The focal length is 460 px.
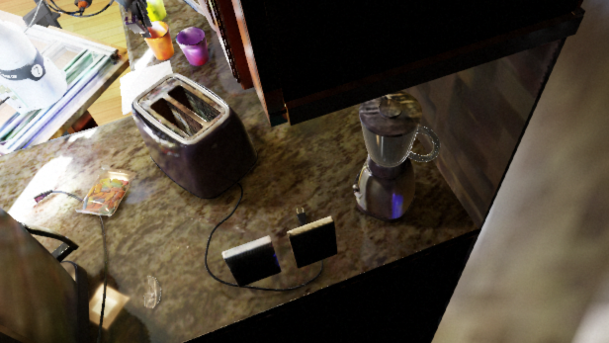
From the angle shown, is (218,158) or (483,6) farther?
(218,158)

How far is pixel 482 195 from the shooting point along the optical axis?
882 millimetres

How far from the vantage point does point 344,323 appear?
113.9cm

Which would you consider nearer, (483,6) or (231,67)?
(483,6)

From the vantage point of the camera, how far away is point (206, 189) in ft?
3.34

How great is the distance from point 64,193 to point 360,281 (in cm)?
72.5

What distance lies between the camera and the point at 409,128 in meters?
0.76

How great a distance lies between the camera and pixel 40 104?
54.92 inches

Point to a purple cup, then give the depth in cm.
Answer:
(195, 50), 128.7 cm

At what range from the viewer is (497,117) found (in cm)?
74.5

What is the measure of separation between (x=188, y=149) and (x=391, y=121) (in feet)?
1.34

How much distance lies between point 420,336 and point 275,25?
1.38m

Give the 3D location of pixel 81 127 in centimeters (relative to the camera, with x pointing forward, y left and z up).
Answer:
(151.4, 71.9, 14.4)

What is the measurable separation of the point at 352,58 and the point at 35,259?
66.9 cm

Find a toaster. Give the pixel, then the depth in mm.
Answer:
(198, 128), 1000 mm

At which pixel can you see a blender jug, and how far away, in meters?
[393, 141], 0.778 meters

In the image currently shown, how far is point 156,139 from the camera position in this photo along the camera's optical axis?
3.198 ft

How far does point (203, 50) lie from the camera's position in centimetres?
130.3

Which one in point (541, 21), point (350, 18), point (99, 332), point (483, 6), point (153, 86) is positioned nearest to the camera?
point (350, 18)

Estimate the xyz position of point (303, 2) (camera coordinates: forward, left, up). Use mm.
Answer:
(397, 1, 145)
